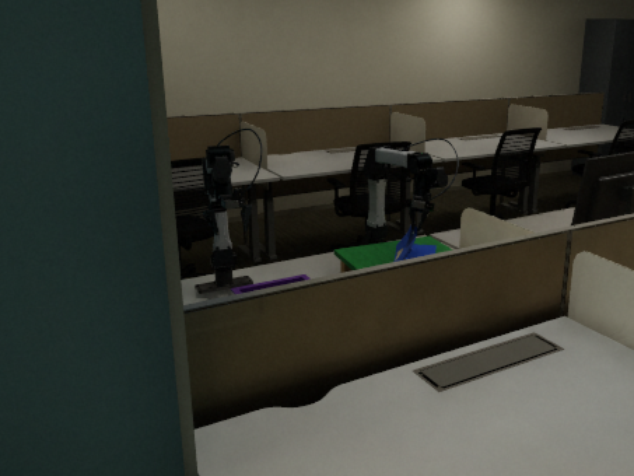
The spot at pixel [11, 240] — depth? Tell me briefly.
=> Approximately 117.0 cm.
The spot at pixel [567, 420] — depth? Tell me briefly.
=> Approximately 164.1 cm.
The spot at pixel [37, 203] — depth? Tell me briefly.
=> Approximately 116.9 cm.
